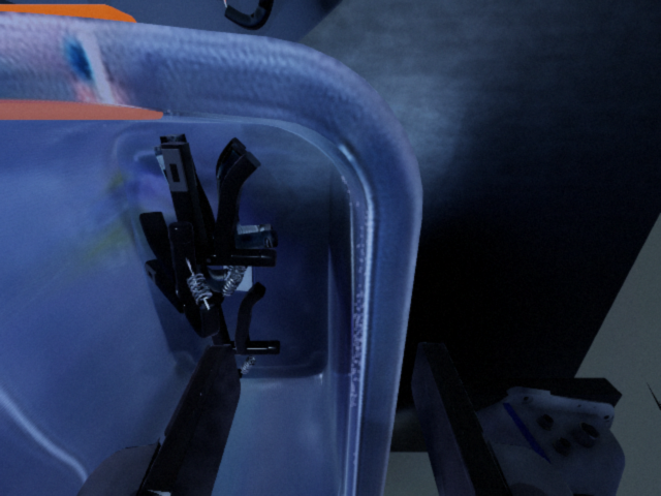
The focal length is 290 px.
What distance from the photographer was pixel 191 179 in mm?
239

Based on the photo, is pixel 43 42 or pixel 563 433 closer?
pixel 43 42

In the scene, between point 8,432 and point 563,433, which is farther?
point 563,433

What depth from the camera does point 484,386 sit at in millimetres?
403

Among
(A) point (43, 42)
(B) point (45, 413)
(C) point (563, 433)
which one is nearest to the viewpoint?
(A) point (43, 42)

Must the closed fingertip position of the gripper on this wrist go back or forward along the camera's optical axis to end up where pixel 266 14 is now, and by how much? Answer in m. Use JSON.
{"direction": "forward", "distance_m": 0.128}

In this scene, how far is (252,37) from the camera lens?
70mm

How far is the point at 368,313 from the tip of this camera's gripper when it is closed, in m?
0.024

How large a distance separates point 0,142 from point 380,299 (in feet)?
0.793

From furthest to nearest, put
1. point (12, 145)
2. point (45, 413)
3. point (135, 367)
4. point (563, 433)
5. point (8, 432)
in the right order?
point (563, 433)
point (135, 367)
point (45, 413)
point (8, 432)
point (12, 145)

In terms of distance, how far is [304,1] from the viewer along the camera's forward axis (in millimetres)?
220

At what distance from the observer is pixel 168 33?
0.070m

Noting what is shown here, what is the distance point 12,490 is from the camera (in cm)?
20.7

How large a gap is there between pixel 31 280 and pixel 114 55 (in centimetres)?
23.2

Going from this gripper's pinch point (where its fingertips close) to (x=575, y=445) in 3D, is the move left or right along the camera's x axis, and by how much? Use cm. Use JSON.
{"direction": "right", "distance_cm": 30.4}

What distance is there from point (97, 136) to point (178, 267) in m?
0.131

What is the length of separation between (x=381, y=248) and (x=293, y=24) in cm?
22.3

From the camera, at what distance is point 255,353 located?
36.5 centimetres

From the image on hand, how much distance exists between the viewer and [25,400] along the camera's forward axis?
0.217 meters

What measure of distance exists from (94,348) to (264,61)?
0.325 meters

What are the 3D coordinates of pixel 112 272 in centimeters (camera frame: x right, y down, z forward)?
(-21.9, 2.4, 29.0)

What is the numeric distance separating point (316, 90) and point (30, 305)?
276 millimetres

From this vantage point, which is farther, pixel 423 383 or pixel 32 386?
pixel 32 386

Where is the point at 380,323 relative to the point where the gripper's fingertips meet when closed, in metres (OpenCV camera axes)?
(0.020, -0.006, 0.017)

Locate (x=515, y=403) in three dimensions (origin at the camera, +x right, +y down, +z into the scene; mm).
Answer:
(253, 212, 394)

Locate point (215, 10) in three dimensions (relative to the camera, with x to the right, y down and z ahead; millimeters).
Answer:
(-91, -186, 227)

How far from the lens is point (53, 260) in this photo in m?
0.229
